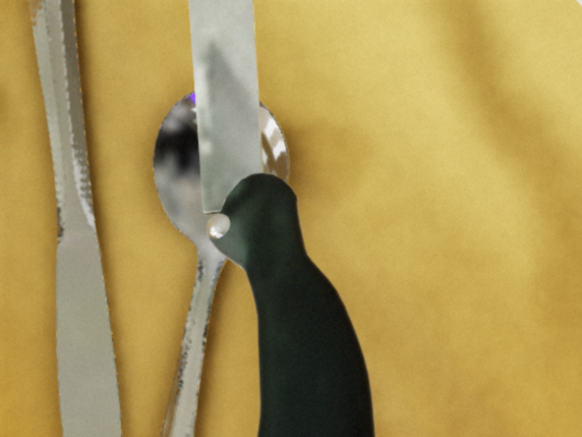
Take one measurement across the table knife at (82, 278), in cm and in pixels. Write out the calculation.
Real size ≈ 1.5 cm
Edge pixels: (56, 281), (104, 276)
Apparent size = √((104 - 56)² + (281 - 276)²) = 48 px
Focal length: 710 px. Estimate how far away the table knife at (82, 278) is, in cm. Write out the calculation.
Depth = focal length × real size / apparent size = 710 × 1.5 / 48 = 22.2 cm
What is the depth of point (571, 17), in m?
0.237
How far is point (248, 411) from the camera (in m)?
0.211
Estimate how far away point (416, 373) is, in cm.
21.3
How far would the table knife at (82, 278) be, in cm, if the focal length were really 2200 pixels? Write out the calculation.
Depth = focal length × real size / apparent size = 2200 × 1.5 / 48 = 68.8 cm
